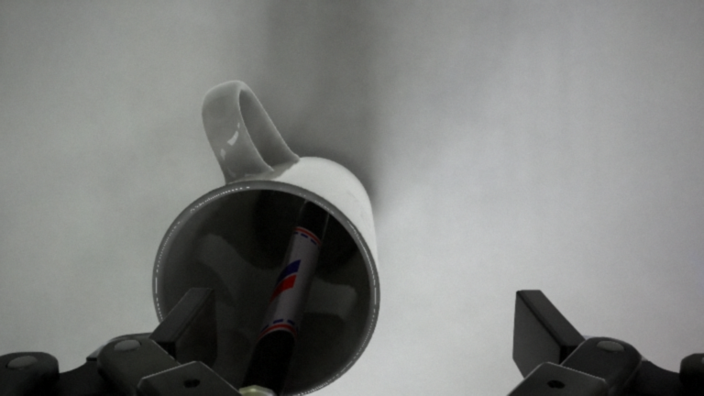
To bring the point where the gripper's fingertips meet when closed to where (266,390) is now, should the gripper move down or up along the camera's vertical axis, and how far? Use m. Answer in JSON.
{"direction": "down", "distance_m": 0.034}

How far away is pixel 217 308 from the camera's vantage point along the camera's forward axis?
250 mm

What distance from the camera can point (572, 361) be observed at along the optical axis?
0.111m

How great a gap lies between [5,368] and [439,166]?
0.813 ft

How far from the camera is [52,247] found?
34.8 centimetres

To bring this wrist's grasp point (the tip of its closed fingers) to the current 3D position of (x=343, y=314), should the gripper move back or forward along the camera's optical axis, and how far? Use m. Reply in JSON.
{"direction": "forward", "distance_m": 0.080}

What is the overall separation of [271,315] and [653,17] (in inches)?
9.73

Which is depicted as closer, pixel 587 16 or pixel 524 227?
pixel 587 16

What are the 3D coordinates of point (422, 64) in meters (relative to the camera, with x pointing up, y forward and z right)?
(0.073, 0.311, 0.038)

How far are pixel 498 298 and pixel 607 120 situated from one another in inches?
4.59

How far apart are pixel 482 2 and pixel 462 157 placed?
0.083 meters

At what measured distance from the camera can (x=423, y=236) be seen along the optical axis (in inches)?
13.00

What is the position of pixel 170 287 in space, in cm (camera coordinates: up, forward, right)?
(-3.4, 21.9, -6.9)

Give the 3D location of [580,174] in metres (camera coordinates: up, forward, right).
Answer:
(0.013, 0.317, 0.127)

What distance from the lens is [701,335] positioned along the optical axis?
33.0cm

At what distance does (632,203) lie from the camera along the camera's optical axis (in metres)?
0.318

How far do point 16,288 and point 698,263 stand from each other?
1.331ft

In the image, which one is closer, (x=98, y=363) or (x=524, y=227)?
(x=98, y=363)

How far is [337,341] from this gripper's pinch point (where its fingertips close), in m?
0.064

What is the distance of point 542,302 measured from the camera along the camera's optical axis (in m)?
0.150

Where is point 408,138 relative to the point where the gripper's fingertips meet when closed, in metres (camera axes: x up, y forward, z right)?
(0.066, 0.144, 0.028)

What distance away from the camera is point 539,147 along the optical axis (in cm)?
31.6

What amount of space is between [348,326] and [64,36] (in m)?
0.233

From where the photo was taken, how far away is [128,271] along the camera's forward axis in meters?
0.347

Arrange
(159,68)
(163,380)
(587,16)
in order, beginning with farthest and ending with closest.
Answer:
(159,68)
(587,16)
(163,380)

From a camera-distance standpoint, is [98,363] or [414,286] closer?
[98,363]

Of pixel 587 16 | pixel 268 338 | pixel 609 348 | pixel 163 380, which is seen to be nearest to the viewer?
pixel 163 380
